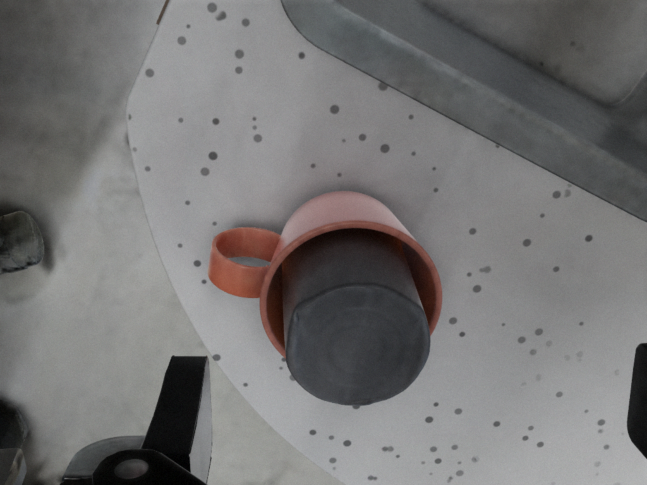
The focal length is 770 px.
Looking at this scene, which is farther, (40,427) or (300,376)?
(40,427)

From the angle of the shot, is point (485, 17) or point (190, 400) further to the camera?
point (485, 17)

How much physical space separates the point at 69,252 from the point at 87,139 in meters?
0.141

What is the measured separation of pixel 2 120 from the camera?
2.691ft

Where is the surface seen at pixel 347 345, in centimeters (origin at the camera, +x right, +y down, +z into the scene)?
(0.7, 3.0, 22.4)

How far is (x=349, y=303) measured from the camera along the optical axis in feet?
0.713

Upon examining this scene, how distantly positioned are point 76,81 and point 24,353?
0.355 metres

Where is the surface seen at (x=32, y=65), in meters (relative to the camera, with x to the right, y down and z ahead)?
(-0.301, -0.182, 0.797)

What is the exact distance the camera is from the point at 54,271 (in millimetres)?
902

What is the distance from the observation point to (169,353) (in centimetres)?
96.1

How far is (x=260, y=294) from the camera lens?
24.6 centimetres

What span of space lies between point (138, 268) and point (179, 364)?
2.581 ft

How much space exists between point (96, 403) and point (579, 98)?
822 mm

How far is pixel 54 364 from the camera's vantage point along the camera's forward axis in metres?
0.958

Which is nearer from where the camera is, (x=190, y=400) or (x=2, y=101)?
(x=190, y=400)

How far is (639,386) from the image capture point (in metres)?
0.153

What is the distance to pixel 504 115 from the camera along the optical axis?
0.261 m
